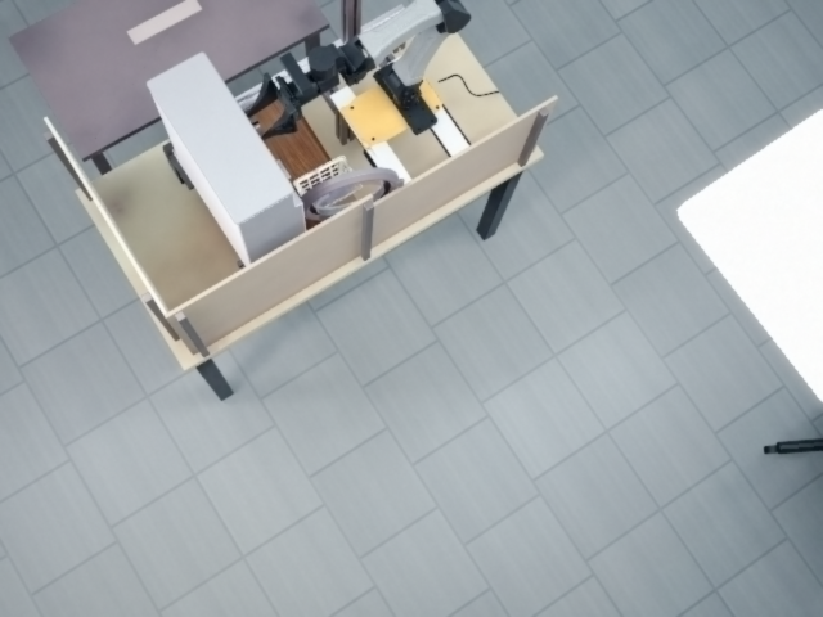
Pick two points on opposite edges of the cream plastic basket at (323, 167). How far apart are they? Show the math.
Physical size ≈ 15.0 cm
Edge pixels: (295, 188), (348, 162)
Size in pixels = √((348 − 295)² + (188 − 162)²) = 59 px
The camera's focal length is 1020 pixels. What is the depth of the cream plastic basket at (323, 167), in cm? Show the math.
Depth = focal length × physical size / size in pixels = 1020 × 15.0 / 59 = 259.3 cm
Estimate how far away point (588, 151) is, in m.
3.66
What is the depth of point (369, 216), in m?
2.40
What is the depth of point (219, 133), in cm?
215.5
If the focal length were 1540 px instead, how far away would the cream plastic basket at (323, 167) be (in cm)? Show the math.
Depth = focal length × physical size / size in pixels = 1540 × 15.0 / 59 = 391.5 cm
